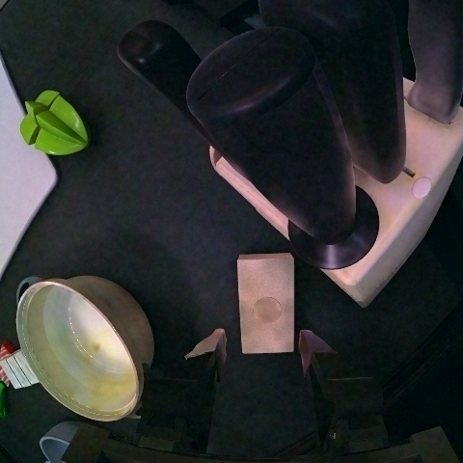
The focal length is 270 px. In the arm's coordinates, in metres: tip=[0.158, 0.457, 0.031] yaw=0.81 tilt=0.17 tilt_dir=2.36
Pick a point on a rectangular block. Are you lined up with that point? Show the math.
Rectangular block: pixel (276, 285)
Where the gripper would land: (262, 326)
Offset right in the picture ≈ 0.009 m
Offset up in the picture ≈ 0.031 m
Picture right, in the arm's axes = (cos(yaw), sin(yaw)) = (cos(0.81), sin(0.81)) = (0.689, 0.724)
Picture up, in the arm's axes = (-sin(yaw), cos(yaw)) = (-0.724, 0.689)
Move = offset right × picture right + offset up × picture up = 0.009 × (0.689, 0.724) + 0.031 × (-0.724, 0.689) = (-0.016, 0.028) m
New position = tip + move = (0.158, 0.457) + (-0.016, 0.028) = (0.142, 0.485) m
Distance to move = √((-0.016)² + 0.028²) = 0.032 m
Lined up (within 0.02 m)? 0.032 ≥ 0.02, so no
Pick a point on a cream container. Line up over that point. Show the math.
Cream container: pixel (83, 354)
Where the gripper would land: (262, 326)
Offset right in the picture ≈ -0.175 m
Offset up in the picture ≈ -0.053 m
Picture right, in the arm's axes = (cos(yaw), sin(yaw)) = (cos(0.81), sin(0.81)) = (0.689, 0.724)
Picture up, in the arm's axes = (-sin(yaw), cos(yaw)) = (-0.724, 0.689)
Move = offset right × picture right + offset up × picture up = -0.175 × (0.689, 0.724) + (-0.053) × (-0.724, 0.689) = (-0.082, -0.163) m
New position = tip + move = (0.158, 0.457) + (-0.082, -0.163) = (0.076, 0.294) m
Distance to move = √((-0.082)² + (-0.163)²) = 0.182 m
Already lined up (within 0.02 m)? 0.182 ≥ 0.02, so no
